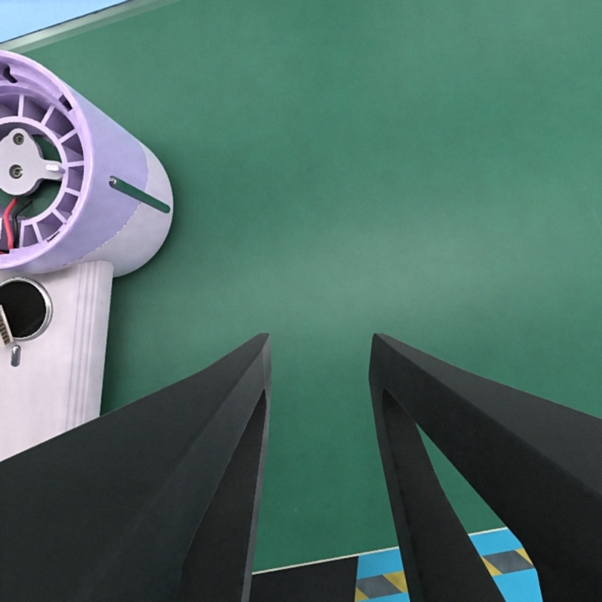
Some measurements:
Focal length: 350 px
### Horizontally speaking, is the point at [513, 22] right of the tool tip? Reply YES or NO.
YES

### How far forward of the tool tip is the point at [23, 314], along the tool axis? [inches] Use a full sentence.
Depth-wise, along the approach, the point at [23, 314] lies in front of the fingers by 1.2 inches.

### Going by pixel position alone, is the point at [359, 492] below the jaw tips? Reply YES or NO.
YES.

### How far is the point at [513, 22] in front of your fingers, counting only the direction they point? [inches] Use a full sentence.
Along the tool axis, the point at [513, 22] sits beyond the tool tip by 5.2 inches.

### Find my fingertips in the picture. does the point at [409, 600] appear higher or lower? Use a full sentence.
In the picture, the point at [409, 600] appears lower than the fingertips.

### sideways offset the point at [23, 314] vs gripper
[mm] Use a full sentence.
To line the gripper up with the point at [23, 314], it needs to move 100 millimeters left.

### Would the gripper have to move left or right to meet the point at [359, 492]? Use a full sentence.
For alignment with the point at [359, 492], the direction of travel is right.

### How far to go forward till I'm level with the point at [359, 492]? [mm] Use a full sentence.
Along the tool axis, the point at [359, 492] sits beyond the tool tip by 21 millimeters.

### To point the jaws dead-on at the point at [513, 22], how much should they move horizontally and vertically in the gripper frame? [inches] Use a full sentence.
Aligning the claw with the point at [513, 22] in the gripper's own frame takes 3.8 inches right and 3.8 inches up.

